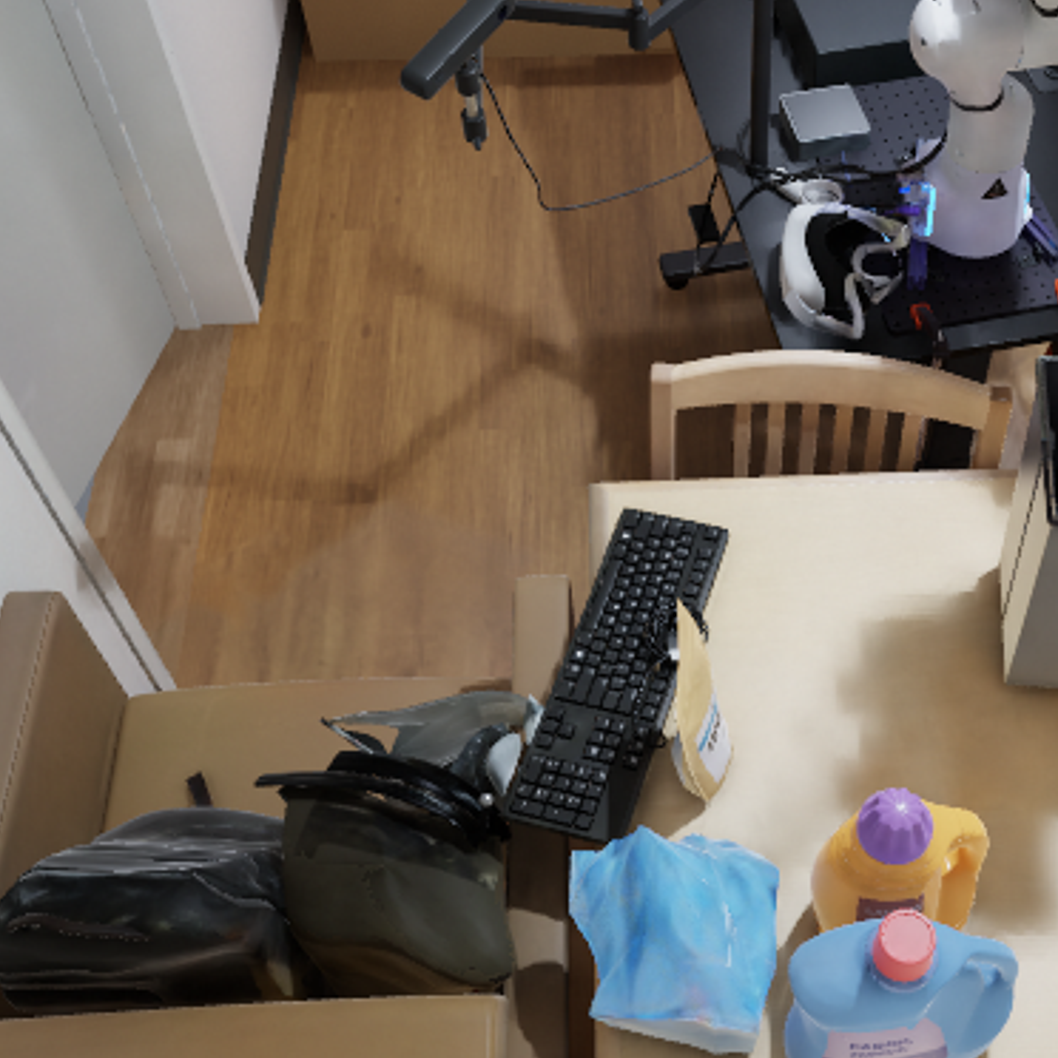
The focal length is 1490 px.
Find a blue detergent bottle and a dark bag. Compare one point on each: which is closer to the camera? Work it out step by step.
Blue detergent bottle: at (846, 985), depth ≈ 131.7 cm
Dark bag: at (351, 871), depth ≈ 162.6 cm
Compare the depths: 131.7 < 162.6
Closer to the camera: blue detergent bottle
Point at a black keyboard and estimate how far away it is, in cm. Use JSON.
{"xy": [590, 772], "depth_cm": 166.8}
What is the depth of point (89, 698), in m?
2.024
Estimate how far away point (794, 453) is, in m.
2.966
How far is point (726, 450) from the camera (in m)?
2.965
